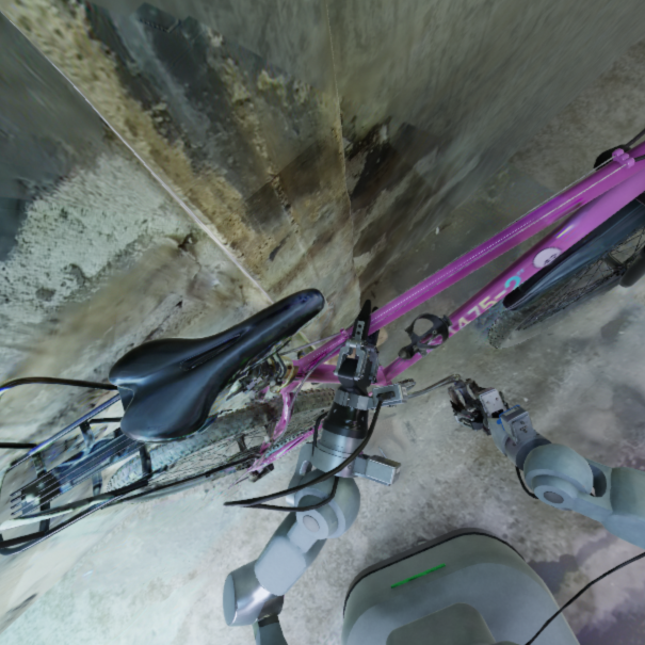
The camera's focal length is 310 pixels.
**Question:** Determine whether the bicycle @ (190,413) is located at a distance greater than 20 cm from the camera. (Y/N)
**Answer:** Y.

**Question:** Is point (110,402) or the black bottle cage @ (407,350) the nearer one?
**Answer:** Point (110,402).

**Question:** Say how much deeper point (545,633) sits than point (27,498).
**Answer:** Around 23.0 cm.

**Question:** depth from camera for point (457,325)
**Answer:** Around 64.5 cm.

